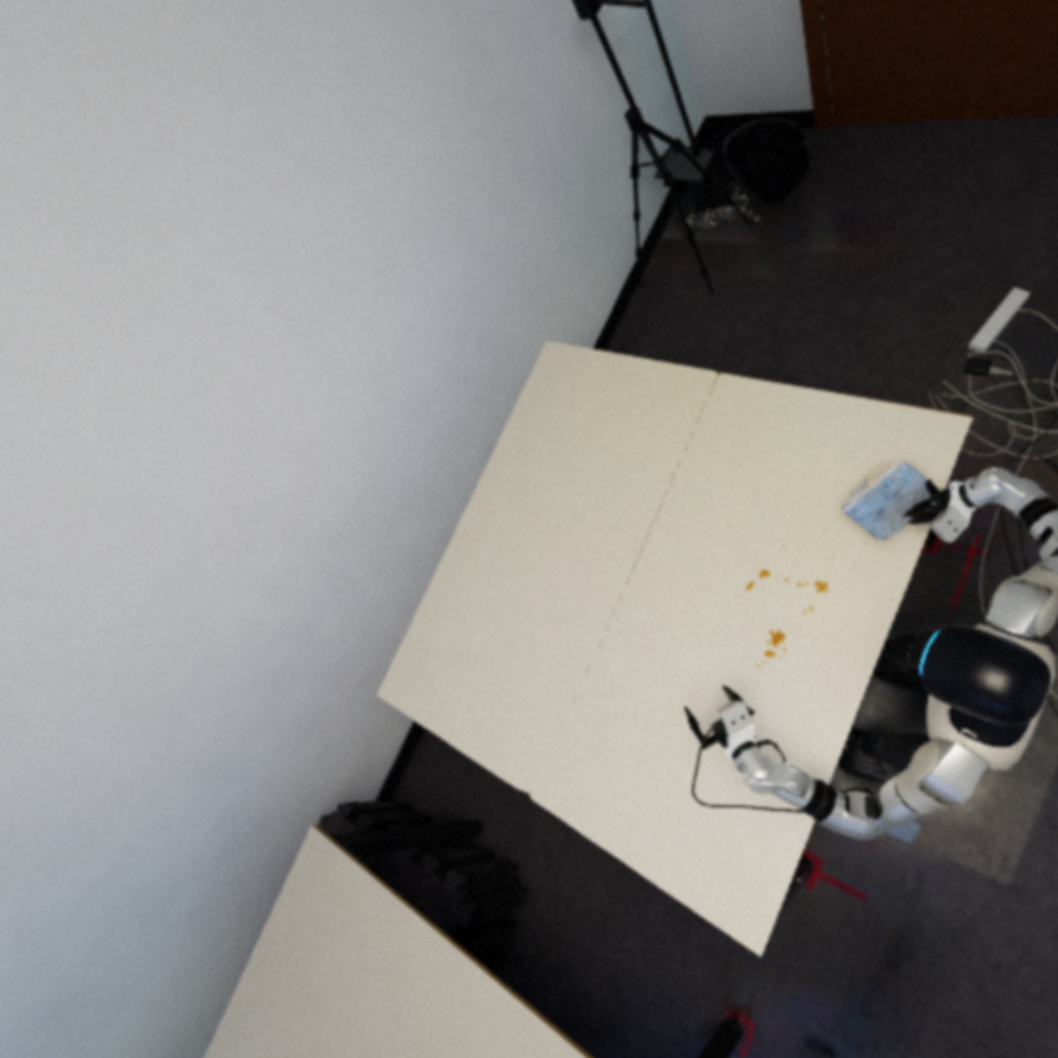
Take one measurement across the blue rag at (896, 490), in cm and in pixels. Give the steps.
True size ≈ 17.2 cm
Edge pixels: (860, 527), (916, 470)
Size in pixels = √((916 − 860)² + (527 − 470)²) = 80 px
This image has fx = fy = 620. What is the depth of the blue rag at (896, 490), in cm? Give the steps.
Depth = focal length × true size ÷ size in pixels = 620 × 17.2 ÷ 80 = 133.3 cm
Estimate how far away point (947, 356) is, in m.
2.190
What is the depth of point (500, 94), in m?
1.988
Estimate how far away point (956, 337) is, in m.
2.196
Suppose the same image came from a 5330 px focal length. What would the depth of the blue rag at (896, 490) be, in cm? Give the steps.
Depth = focal length × true size ÷ size in pixels = 5330 × 17.2 ÷ 80 = 1146.0 cm
